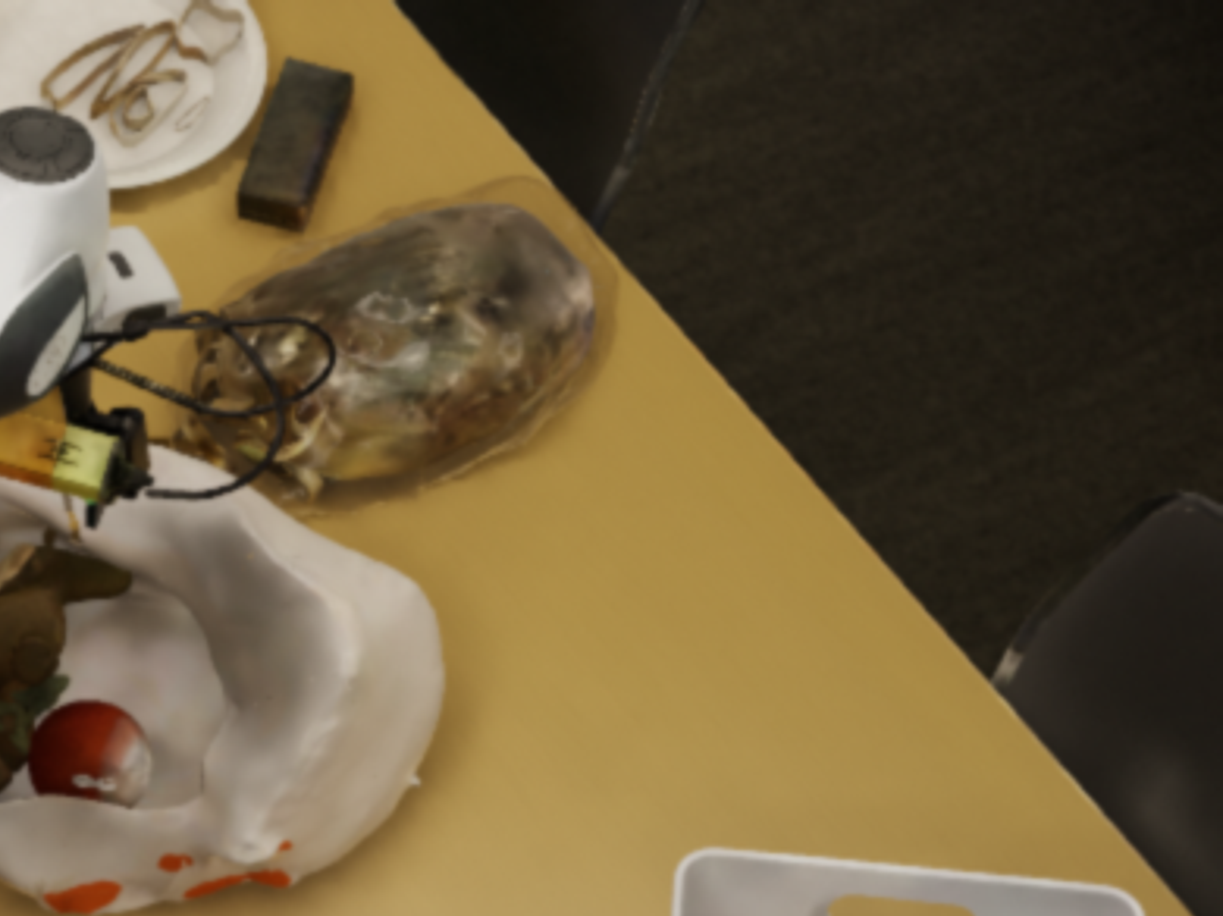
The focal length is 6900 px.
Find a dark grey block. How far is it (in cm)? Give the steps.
Pixel: (280, 149)
Endpoints: (257, 132), (331, 159)
Apparent size = sqrt((331 - 257)^2 + (159 - 132)^2) = 79 px
Real size ≈ 5.4 cm
Distance from the camera = focal length * real size / apparent size = 6900 * 5.4 / 79 = 471.6 cm
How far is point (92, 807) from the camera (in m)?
4.29
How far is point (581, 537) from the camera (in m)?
4.52
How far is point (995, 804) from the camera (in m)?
4.41
